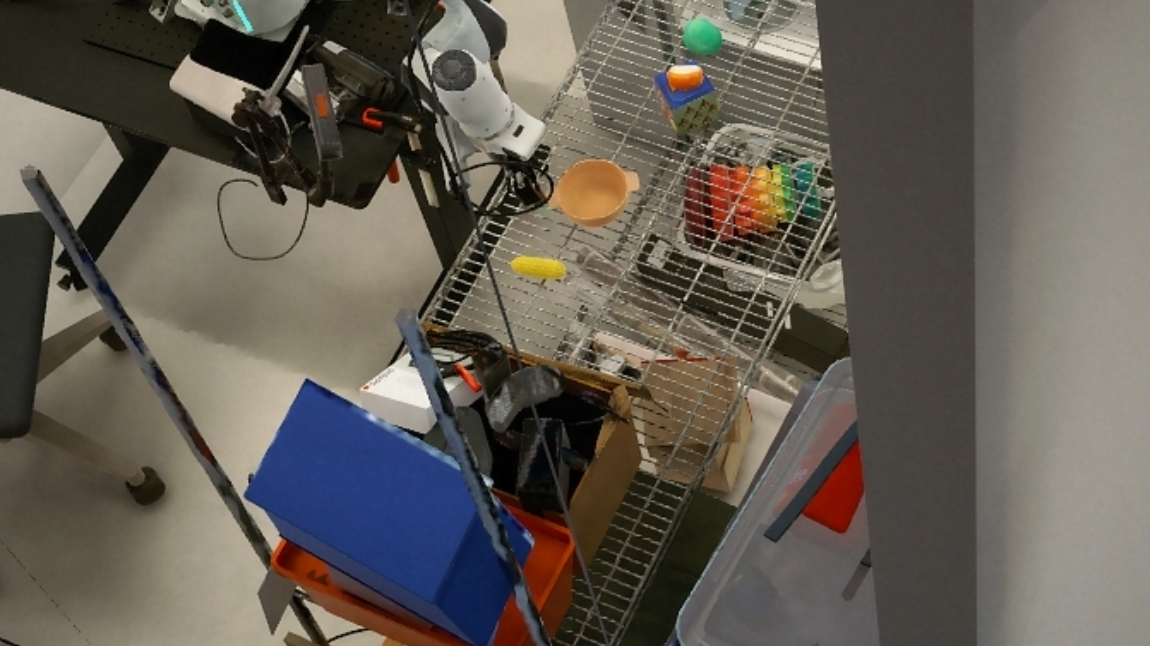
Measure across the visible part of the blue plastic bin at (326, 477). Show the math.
Real size ≈ 21.5 cm
Opposite edges: (359, 582), (435, 447)
Size in pixels = √((435 − 359)² + (582 − 447)²) = 155 px
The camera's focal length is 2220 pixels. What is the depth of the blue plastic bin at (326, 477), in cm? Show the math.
Depth = focal length × real size ÷ size in pixels = 2220 × 21.5 ÷ 155 = 307.9 cm
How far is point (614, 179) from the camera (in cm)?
368.5
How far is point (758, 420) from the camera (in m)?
3.92
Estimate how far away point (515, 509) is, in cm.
319.8
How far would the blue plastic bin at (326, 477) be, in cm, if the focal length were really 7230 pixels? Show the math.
Depth = focal length × real size ÷ size in pixels = 7230 × 21.5 ÷ 155 = 1002.9 cm
